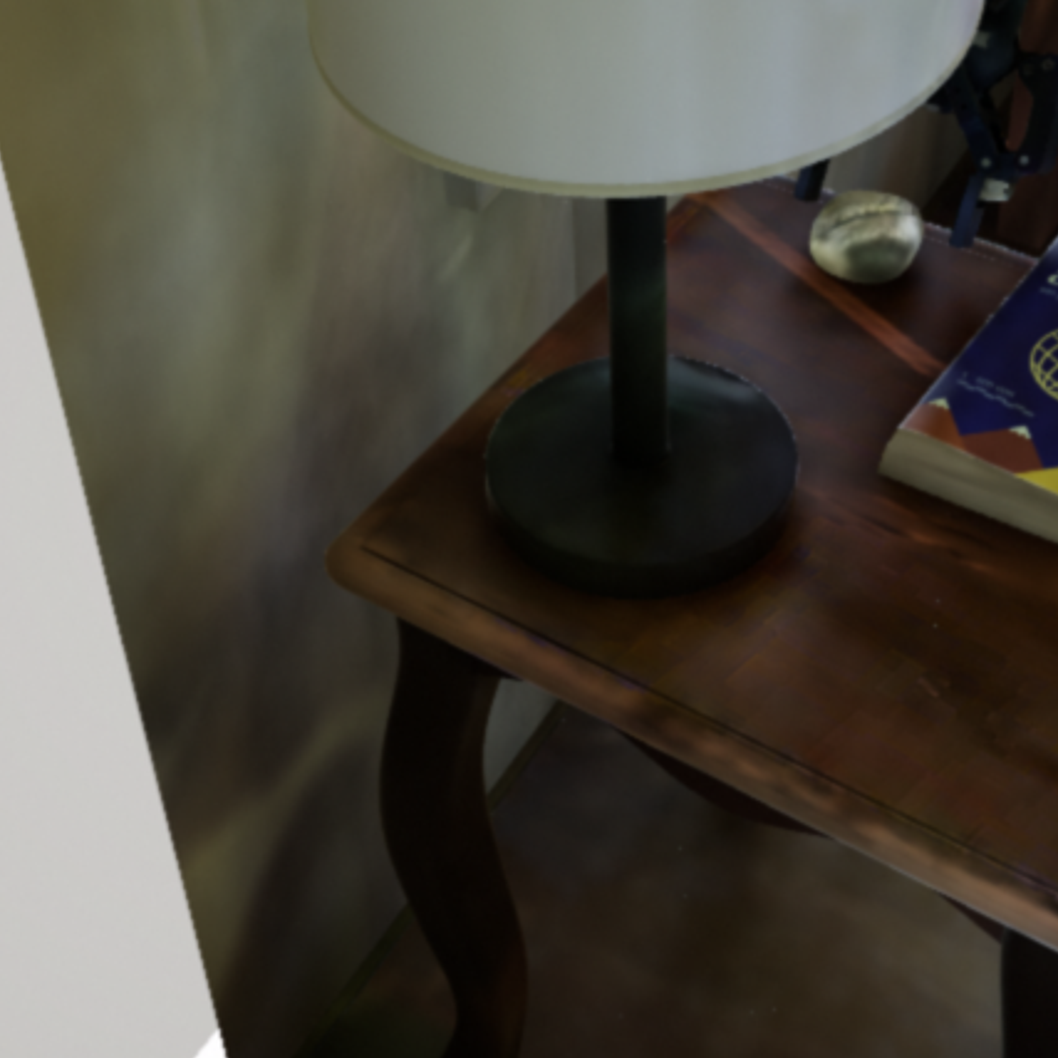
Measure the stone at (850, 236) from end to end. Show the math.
Actual size ≈ 5.6 cm
Edges: (810, 236), (921, 236)
Size in pixels = 921 - 810 = 111 px
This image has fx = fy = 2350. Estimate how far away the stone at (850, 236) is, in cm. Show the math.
Distance = focal length * actual size / size in pixels = 2350 * 5.6 / 111 = 118.6 cm
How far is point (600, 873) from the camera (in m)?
1.595
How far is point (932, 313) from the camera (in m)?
1.193
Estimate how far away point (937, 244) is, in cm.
123.2
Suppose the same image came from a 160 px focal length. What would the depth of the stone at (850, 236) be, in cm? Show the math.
Distance = focal length * actual size / size in pixels = 160 * 5.6 / 111 = 8.1 cm
